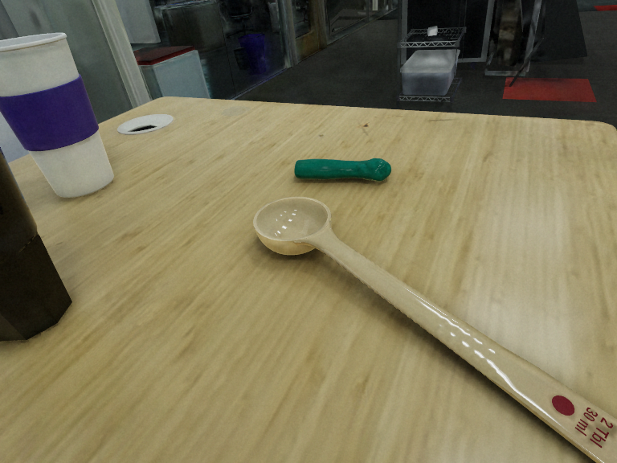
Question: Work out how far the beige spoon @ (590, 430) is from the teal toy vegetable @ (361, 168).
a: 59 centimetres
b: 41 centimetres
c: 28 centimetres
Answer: c

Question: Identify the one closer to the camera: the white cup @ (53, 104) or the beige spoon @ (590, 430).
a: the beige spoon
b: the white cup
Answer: a

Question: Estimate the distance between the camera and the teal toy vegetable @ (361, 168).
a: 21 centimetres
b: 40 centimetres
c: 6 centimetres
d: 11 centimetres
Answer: b

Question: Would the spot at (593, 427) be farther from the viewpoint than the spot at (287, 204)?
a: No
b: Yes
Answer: a

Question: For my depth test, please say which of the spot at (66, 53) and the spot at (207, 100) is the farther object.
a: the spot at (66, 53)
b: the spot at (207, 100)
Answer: b

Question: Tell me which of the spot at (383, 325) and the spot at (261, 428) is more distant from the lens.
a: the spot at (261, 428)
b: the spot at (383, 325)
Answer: b

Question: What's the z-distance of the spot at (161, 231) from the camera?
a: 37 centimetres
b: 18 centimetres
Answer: a

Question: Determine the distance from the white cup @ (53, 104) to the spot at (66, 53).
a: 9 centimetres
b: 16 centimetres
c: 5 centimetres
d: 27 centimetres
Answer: c

